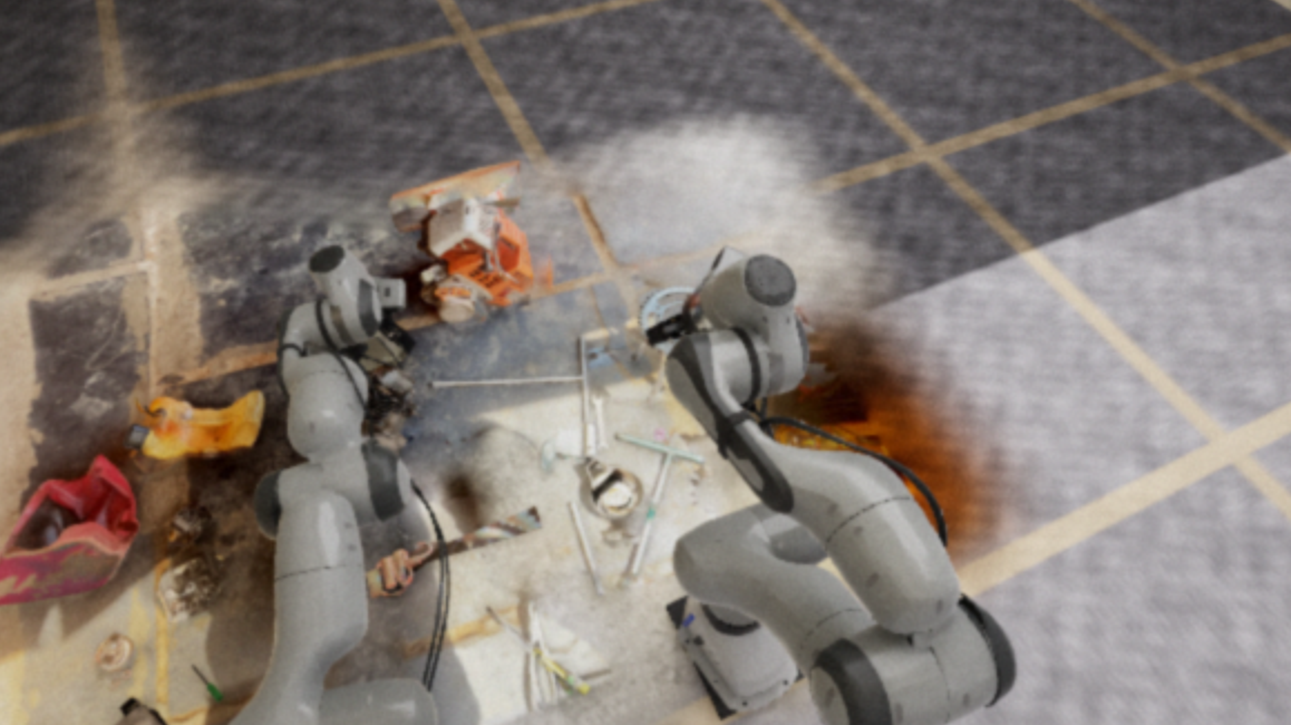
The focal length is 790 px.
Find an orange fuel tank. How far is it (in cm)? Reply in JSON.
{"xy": [208, 433], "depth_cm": 155.0}
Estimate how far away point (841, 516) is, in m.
0.82
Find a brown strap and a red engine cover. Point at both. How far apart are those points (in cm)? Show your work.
Brown strap: pixel (404, 569), depth ≈ 140.8 cm
Red engine cover: pixel (68, 549), depth ≈ 131.9 cm
Gap across the image ≈ 54.4 cm
Depth gap = 140.8 - 131.9 = 8.9 cm
Straight-line distance = √(gap across the image² + depth gap²) = √(54.4² + 8.9²) = 55.1 cm
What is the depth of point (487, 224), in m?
1.64
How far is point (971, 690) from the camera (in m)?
0.78
